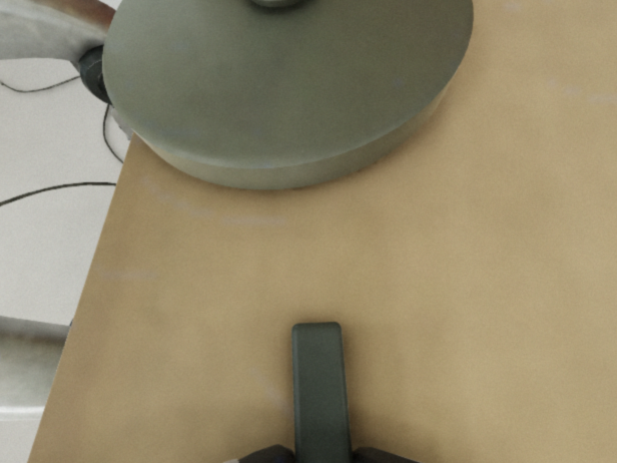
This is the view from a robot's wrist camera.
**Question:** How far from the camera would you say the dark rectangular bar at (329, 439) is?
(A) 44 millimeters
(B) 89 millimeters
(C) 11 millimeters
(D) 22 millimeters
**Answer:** (B)

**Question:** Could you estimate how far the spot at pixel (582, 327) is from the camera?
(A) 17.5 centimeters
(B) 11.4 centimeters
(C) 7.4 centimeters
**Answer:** (B)

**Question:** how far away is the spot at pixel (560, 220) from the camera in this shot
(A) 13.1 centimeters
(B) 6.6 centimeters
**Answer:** (A)

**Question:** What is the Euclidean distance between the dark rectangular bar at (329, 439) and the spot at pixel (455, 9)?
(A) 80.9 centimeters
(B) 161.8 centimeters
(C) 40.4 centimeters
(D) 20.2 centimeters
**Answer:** (D)

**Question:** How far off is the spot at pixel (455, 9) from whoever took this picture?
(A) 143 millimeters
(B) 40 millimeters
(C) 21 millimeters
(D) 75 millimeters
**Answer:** (A)

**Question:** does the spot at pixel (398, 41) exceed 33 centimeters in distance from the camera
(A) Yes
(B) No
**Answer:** (B)

